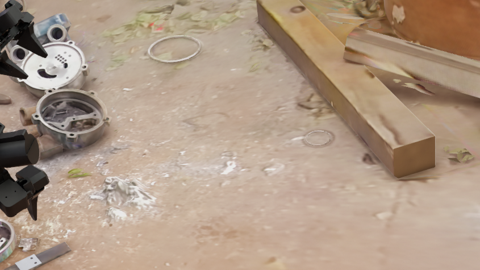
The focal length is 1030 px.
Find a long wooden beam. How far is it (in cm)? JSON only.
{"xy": [391, 137], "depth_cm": 218.8}
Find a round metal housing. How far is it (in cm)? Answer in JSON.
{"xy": [74, 122], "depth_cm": 244.8}
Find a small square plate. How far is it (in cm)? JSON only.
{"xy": [21, 265], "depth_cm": 206.1}
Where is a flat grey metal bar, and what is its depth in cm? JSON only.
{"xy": [52, 253], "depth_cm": 208.8}
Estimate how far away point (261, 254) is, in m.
2.033
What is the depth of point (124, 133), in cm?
244.9
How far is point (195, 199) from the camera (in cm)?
220.3
